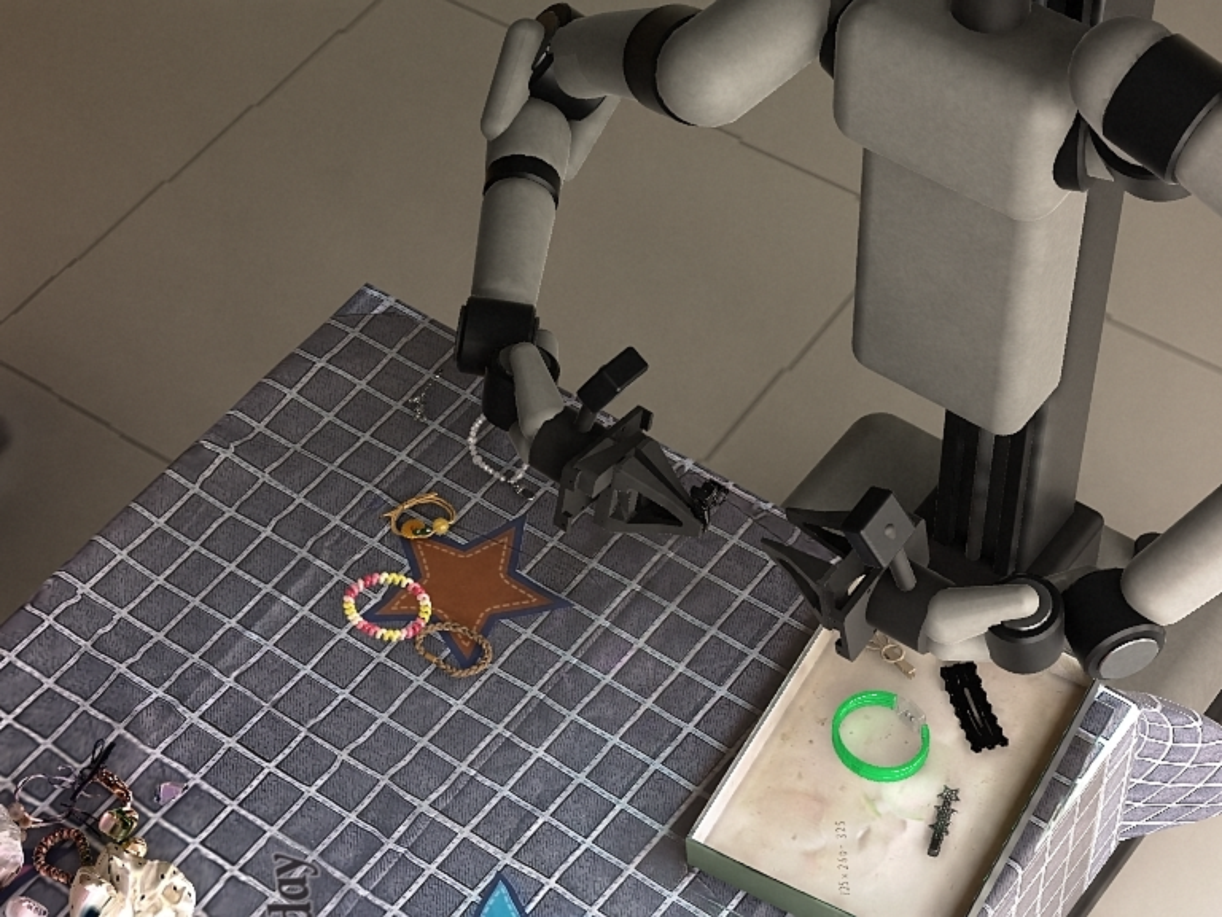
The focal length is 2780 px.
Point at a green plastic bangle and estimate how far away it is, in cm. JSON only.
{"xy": [896, 774], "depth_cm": 211.6}
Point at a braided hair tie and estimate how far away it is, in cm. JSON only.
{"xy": [438, 626], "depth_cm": 223.3}
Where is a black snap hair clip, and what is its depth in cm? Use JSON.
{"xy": [996, 737], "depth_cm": 213.9}
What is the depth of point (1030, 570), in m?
2.663
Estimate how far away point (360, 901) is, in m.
2.077
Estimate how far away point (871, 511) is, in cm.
192.2
